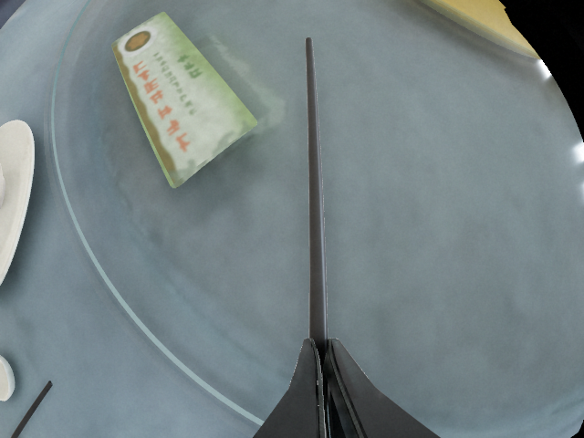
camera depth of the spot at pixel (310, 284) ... 10.3cm
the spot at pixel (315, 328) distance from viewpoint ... 9.7cm
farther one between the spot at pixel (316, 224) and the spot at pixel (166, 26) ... The spot at pixel (166, 26)
